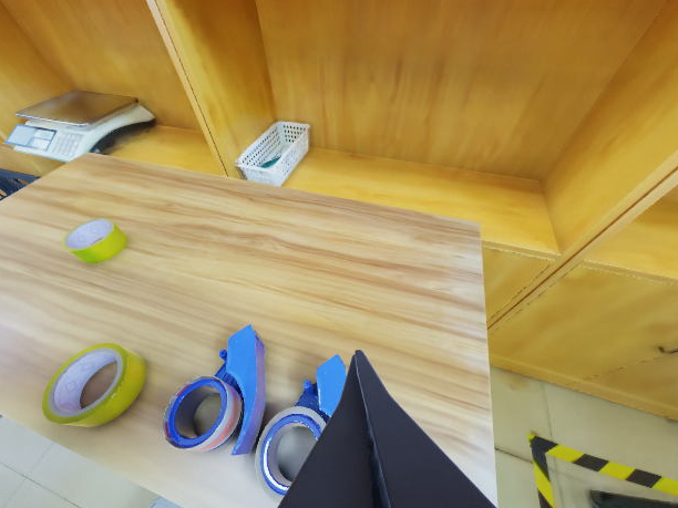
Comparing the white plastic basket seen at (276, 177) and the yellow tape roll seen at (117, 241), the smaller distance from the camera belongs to the yellow tape roll.
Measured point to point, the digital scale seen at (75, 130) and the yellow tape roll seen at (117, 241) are 0.647 metres apart.
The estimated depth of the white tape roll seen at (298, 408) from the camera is 0.307 metres.
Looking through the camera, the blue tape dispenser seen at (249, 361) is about 0.323 metres away.
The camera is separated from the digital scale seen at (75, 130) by 0.823 metres.
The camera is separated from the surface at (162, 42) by 0.771 metres.
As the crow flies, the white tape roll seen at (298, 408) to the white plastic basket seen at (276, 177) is 0.583 metres.
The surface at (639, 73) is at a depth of 0.484 metres.
